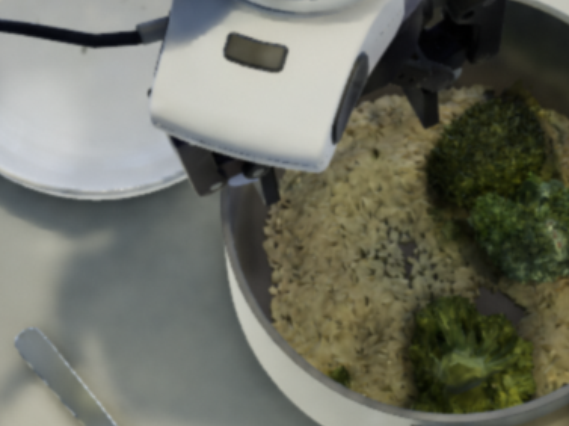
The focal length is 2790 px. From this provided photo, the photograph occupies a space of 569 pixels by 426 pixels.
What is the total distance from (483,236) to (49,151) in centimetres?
21.2

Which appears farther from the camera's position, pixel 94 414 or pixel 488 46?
pixel 94 414

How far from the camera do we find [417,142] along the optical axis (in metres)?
1.315

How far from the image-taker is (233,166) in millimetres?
1102

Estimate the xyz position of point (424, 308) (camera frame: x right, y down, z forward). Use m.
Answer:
(0.064, 0.044, 1.276)

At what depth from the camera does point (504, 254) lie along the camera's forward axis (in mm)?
1277

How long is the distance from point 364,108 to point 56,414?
0.671ft

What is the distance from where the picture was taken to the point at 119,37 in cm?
99.3

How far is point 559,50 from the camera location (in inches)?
49.60

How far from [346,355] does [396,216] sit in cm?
7.2

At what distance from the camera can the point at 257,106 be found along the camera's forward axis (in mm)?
941

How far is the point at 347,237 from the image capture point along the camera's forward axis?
1.303 meters

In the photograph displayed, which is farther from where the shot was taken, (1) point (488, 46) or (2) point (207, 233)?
(2) point (207, 233)

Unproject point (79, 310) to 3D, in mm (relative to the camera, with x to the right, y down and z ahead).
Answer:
(-97, 46, 1316)

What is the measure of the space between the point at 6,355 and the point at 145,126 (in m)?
0.128

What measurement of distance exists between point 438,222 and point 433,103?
0.180 meters

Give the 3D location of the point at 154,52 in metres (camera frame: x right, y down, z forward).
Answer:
(-0.063, -0.078, 1.348)

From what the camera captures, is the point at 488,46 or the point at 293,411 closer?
the point at 488,46

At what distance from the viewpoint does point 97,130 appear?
4.378 feet

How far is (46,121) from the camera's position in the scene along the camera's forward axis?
133.5cm

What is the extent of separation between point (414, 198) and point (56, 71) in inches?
7.29
